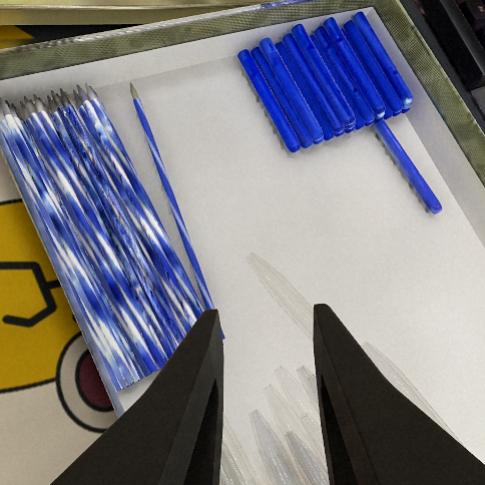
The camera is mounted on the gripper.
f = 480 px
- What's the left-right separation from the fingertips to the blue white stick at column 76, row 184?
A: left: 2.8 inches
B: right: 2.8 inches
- A
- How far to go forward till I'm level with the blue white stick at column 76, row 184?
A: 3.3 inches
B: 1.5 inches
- A
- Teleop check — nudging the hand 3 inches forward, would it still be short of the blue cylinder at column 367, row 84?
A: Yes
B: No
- A
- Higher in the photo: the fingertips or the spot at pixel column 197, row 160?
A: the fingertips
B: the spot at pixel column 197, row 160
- B
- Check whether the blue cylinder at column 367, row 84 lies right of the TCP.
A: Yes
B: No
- A
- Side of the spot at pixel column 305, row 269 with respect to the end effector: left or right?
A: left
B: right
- B
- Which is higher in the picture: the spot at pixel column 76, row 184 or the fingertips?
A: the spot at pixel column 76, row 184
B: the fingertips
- A
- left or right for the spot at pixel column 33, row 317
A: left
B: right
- A
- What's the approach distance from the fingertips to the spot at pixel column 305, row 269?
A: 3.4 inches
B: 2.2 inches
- A
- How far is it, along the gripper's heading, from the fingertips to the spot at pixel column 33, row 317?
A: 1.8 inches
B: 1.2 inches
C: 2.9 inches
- A
